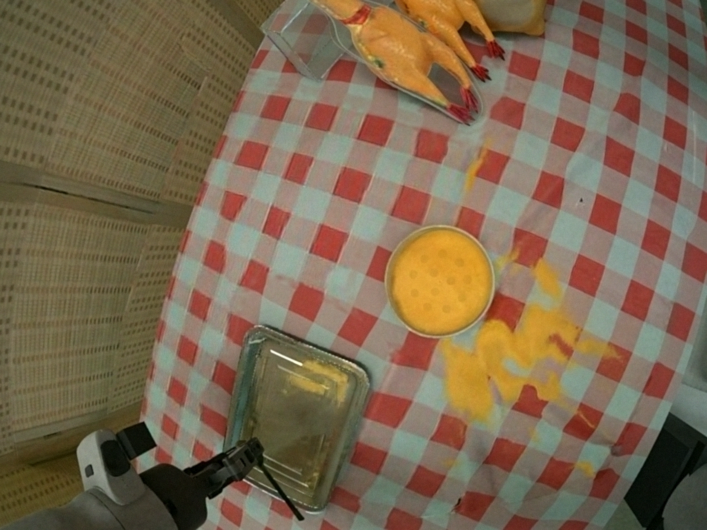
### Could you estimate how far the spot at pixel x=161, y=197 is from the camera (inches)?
Approx. 26.3in

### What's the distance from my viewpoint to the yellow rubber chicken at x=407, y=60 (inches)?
Approx. 13.3in

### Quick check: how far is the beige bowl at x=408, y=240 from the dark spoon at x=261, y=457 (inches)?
Approx. 12.5in

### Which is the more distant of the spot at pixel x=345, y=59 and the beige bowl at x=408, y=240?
The spot at pixel x=345, y=59

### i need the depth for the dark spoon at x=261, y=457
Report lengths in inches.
Approx. 14.9in

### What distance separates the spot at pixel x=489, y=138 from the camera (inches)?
Approx. 15.4in

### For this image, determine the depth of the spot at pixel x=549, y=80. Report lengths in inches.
Approx. 14.4in

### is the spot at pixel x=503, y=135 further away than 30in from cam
No

